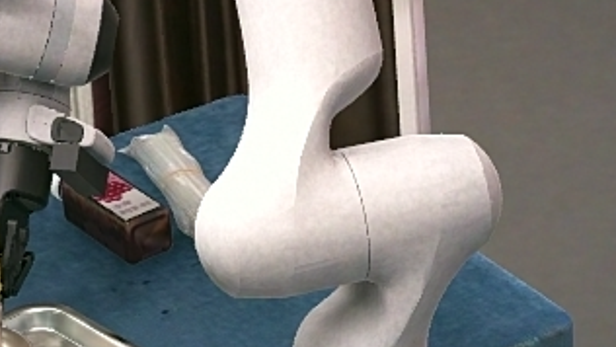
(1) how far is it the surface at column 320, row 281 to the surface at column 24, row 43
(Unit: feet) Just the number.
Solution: 1.7
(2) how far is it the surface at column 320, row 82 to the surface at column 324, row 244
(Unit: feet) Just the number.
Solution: 0.4
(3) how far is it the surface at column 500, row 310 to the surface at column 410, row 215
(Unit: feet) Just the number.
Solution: 1.9
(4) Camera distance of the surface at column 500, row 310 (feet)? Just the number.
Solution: 13.3
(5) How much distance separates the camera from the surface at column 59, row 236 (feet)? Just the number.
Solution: 13.9
